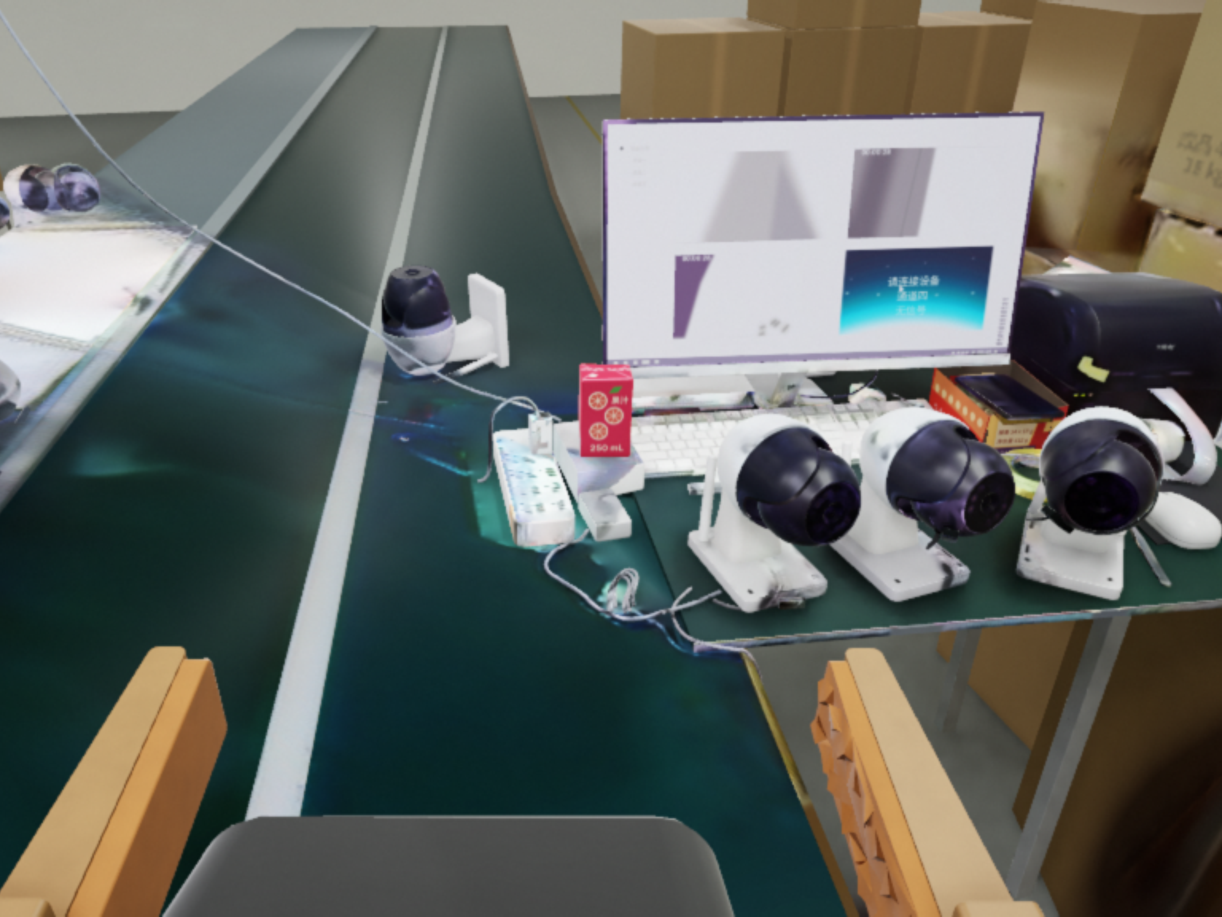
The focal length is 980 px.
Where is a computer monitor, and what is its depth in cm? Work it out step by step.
Pixel: (928, 214)
Edges: (603, 265), (1022, 257)
Span in the image = √((1022 - 603)² + (265 - 257)²) = 419 px
True span ≈ 55.1 cm
Depth = focal length × true span / span in the image = 980 × 55.1 / 419 = 128.9 cm
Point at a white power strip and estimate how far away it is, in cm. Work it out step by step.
Pixel: (522, 487)
Edges: (501, 489), (561, 474)
Span in the image = √((561 - 501)² + (489 - 474)²) = 62 px
True span ≈ 7.9 cm
Depth = focal length × true span / span in the image = 980 × 7.9 / 62 = 124.9 cm
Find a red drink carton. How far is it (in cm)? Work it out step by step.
Pixel: (608, 387)
Edges: (606, 364), (606, 456)
Span in the image = 456 - 364 = 92 px
True span ≈ 11.8 cm
Depth = focal length × true span / span in the image = 980 × 11.8 / 92 = 125.7 cm
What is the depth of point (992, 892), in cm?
8.9
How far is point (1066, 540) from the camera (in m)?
1.122
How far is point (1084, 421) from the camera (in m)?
1.035
